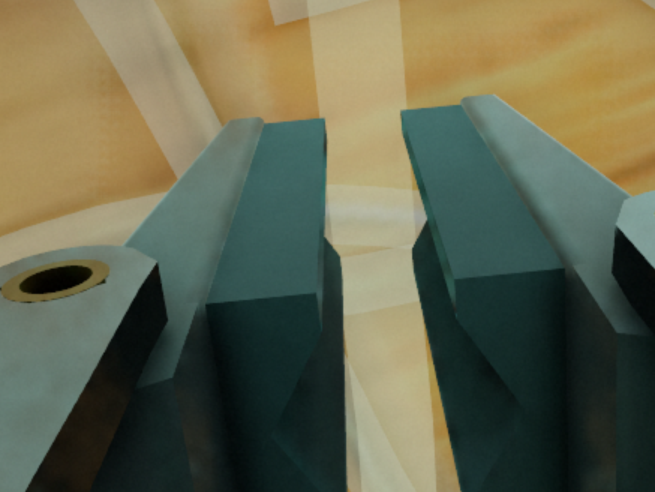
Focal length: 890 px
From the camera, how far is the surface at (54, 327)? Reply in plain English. The surface at (54, 327) sits about 4.5 cm away.
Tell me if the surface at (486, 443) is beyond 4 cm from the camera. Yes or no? yes
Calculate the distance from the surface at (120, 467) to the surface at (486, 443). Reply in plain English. Somewhere around 3.0 cm.
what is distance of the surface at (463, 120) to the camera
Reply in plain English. Looks like 10.1 cm.
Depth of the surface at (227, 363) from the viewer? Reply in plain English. 6.2 cm from the camera.
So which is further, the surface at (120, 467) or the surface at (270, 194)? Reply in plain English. The surface at (270, 194) is further.
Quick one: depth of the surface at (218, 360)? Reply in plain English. Close to 6.2 cm.
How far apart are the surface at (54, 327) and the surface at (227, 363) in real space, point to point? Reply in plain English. That's roughly 1.8 cm.
